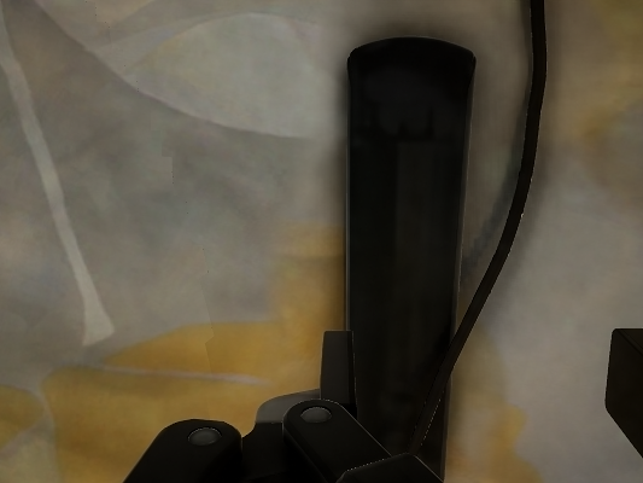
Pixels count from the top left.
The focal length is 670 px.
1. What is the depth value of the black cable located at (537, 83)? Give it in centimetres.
26.0cm
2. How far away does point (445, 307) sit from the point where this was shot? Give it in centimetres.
28.3cm
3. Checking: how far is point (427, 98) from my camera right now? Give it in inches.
9.8in
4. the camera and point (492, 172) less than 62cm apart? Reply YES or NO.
YES
